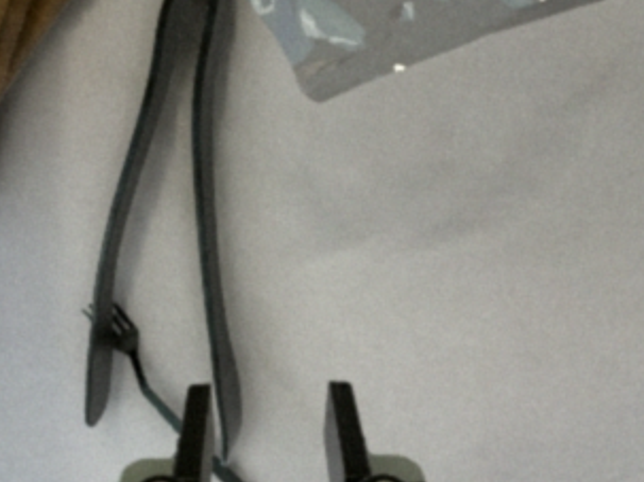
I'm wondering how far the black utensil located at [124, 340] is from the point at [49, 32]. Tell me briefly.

Around 14.7 cm.

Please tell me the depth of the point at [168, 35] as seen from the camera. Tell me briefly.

The depth is 18.3 cm.

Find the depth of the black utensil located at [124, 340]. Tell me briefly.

Around 25.6 cm.

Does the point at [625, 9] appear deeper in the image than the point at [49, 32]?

No.

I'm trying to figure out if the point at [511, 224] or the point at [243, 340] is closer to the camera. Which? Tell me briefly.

The point at [511, 224] sits closer.

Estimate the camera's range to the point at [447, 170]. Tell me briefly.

The camera is 19.6 cm from the point at [447, 170].

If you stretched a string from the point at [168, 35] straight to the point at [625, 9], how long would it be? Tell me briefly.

About 15.4 cm.

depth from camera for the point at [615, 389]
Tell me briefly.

It's roughly 21.0 cm from the lens.

